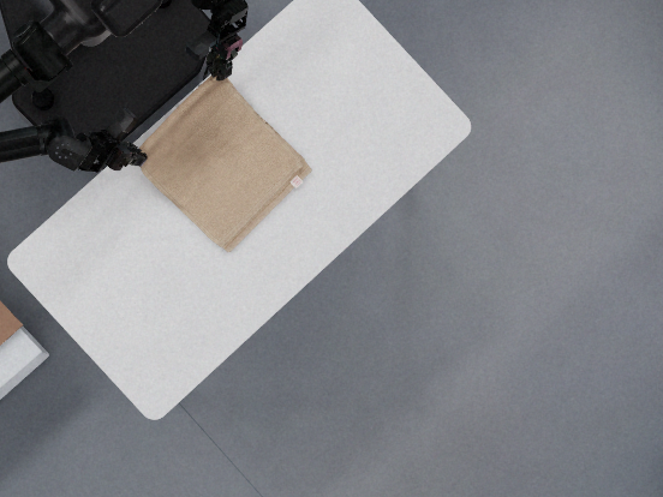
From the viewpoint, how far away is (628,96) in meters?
5.454

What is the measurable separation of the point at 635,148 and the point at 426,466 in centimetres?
124.3

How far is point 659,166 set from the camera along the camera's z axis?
5.444 m

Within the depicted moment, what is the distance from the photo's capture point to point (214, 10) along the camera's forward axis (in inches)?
163.60

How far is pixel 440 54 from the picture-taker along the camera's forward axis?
17.740 ft

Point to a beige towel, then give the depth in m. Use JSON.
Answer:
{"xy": [211, 157], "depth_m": 4.495}

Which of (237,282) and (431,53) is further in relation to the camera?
(431,53)

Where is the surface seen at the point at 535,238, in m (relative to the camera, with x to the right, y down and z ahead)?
(0.659, -0.033, 5.383)

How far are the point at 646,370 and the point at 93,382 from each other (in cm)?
177.3

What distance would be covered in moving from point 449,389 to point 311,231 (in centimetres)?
103.2

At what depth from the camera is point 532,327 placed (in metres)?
5.357

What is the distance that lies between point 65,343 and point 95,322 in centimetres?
79.7

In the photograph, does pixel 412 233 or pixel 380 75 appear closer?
pixel 380 75

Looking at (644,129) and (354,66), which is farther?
(644,129)

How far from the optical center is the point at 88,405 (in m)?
5.202

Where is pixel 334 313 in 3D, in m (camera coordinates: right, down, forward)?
(0.010, 0.208, 5.300)

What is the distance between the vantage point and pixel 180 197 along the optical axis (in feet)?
14.701

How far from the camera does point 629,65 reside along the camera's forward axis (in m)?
5.464
